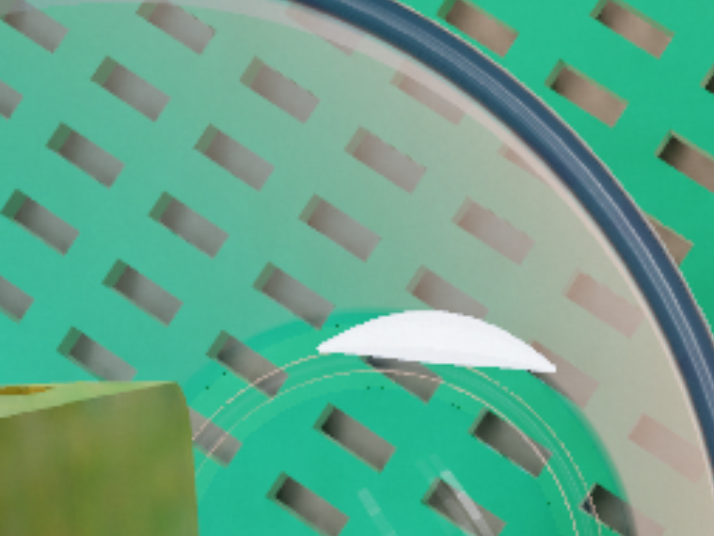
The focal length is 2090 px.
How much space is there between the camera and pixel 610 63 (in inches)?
7.42

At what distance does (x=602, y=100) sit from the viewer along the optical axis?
0.19 m

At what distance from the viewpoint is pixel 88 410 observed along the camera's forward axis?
3.21 inches

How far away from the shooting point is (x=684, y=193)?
0.610 ft

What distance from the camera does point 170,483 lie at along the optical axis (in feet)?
0.31

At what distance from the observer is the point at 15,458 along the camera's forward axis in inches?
2.82

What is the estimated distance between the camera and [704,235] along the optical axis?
0.18 m
